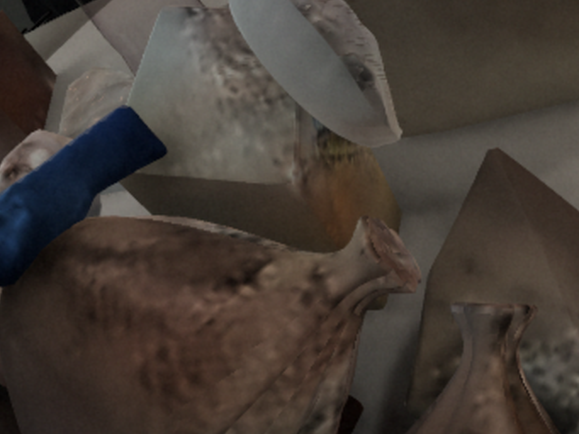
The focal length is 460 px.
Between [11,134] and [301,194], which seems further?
[11,134]

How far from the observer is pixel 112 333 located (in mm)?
91

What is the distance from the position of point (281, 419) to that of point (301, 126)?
84 millimetres

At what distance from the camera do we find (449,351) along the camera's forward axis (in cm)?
10.8

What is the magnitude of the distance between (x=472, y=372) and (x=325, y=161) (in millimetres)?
84

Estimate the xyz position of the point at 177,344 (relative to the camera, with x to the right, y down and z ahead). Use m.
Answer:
(-0.022, 0.025, 0.084)

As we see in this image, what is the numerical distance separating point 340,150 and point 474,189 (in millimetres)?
49

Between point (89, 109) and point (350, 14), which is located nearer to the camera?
point (350, 14)

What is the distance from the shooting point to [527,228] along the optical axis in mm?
119

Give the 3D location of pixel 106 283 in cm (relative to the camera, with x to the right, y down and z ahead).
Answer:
(-4.1, 1.6, 9.6)

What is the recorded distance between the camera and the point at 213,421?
0.268 feet

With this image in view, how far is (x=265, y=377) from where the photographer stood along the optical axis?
0.085 meters

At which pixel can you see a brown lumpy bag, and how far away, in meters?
(124, 355), 0.086 meters

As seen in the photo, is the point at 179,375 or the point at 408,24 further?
the point at 408,24

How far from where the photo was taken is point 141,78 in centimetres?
15.1

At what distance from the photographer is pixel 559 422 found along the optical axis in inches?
3.59

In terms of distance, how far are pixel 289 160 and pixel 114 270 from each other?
6.0 cm

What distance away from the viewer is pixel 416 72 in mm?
205
